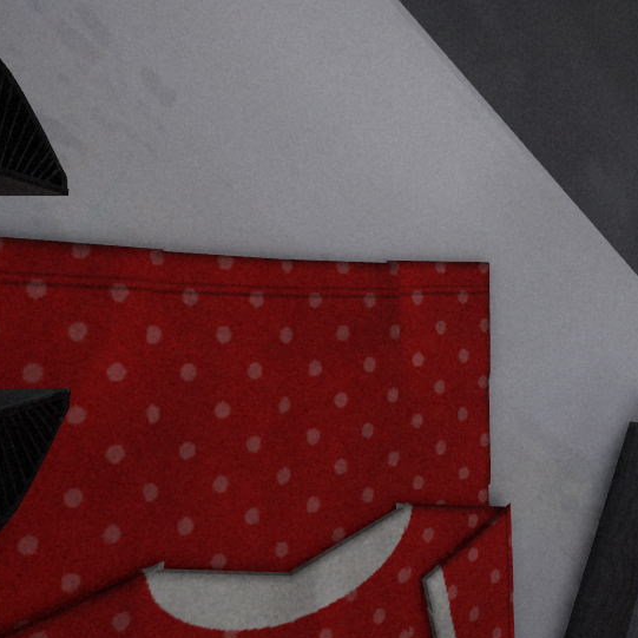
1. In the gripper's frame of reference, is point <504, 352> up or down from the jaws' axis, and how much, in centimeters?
down: 3.9 cm
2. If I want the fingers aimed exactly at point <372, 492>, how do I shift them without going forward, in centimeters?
right: 8.1 cm, down: 11.2 cm
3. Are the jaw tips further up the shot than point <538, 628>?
yes
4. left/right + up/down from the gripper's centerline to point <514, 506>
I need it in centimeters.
right: 17.2 cm, down: 14.0 cm
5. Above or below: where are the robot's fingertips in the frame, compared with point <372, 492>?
above
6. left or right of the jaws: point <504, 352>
right
